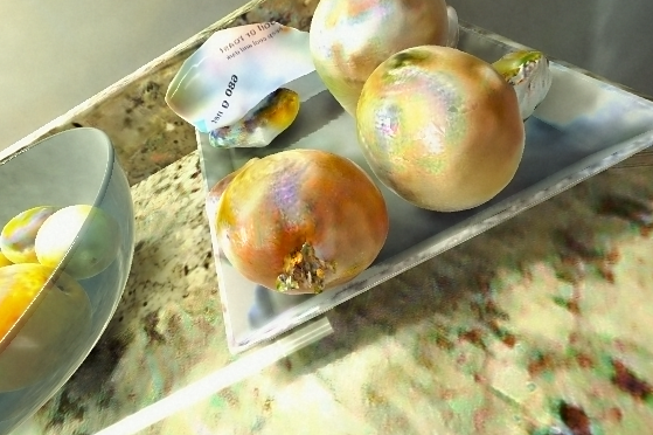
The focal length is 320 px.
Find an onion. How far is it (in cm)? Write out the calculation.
Pixel: (422, 112)
Edges: (440, 47), (440, 211)
Apparent size = 211 - 47 = 164 px
True size ≈ 8.2 cm
Distance = focal length · true size / apparent size = 320 · 8.2 / 164 = 16.0 cm
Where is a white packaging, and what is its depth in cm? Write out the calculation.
Pixel: (206, 87)
Edges: (202, 131), (295, 28)
Apparent size = √((295 - 202)² + (131 - 28)²) = 139 px
True size ≈ 12.2 cm
Distance = focal length · true size / apparent size = 320 · 12.2 / 139 = 28.1 cm
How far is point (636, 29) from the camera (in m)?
0.510
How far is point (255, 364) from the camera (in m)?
0.205
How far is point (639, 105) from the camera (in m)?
0.175
